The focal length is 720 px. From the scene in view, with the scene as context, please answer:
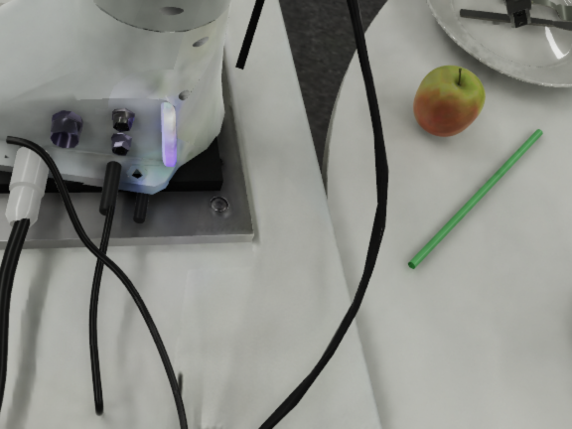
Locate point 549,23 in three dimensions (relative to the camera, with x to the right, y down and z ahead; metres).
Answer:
(0.314, -0.228, 0.868)

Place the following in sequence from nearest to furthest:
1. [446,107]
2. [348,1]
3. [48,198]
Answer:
[348,1] < [48,198] < [446,107]

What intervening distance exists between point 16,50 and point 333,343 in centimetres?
30.8

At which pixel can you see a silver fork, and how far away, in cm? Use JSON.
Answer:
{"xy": [564, 11], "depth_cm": 90.4}

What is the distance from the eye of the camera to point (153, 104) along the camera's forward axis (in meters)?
0.521

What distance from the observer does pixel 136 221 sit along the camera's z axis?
22.27 inches

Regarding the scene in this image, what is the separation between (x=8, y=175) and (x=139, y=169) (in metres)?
0.101

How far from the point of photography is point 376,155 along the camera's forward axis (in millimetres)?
434

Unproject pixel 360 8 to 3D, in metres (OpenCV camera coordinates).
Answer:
(0.203, -0.557, 1.952)

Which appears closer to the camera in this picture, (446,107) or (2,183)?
(2,183)

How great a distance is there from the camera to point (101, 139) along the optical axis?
0.556 metres

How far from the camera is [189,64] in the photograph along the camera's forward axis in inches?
20.26

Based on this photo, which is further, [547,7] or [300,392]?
[547,7]

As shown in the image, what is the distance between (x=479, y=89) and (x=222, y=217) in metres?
0.304

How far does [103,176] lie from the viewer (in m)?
0.563

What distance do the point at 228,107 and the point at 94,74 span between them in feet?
0.572

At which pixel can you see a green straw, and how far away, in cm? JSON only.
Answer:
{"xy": [490, 185], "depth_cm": 73.6}

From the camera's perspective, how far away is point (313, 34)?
185.9 cm

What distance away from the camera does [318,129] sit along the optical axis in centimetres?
169.7
